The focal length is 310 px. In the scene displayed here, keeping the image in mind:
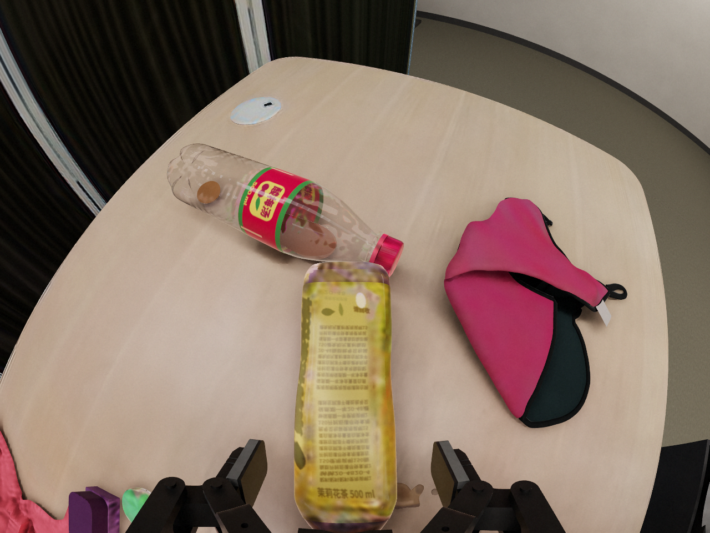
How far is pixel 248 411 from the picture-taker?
204 millimetres

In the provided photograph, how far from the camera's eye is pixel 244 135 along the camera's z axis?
36.3 cm

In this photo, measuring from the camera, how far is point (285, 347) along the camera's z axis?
0.23 meters

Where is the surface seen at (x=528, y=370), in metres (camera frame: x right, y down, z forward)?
(0.130, 0.078, 0.199)

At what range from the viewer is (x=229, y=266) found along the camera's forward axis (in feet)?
0.87

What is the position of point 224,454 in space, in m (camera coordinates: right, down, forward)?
(-0.096, 0.138, 0.187)

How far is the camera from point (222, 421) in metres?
0.20

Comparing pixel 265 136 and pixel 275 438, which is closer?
pixel 275 438

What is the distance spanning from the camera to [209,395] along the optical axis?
20.9 cm

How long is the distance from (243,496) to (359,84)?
505 mm

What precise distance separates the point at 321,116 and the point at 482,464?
16.59 inches

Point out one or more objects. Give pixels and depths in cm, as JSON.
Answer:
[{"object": "clear bottle", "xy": [255, 210], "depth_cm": 22.8}, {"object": "yellow drink bottle", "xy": [345, 352], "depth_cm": 17.3}]

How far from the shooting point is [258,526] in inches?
2.73

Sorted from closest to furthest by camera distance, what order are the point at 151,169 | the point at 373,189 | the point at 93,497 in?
the point at 93,497, the point at 373,189, the point at 151,169

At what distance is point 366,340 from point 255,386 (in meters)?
0.10

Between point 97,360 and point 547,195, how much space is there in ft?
1.68

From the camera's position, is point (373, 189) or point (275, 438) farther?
point (373, 189)

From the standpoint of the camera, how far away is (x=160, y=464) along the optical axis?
176mm
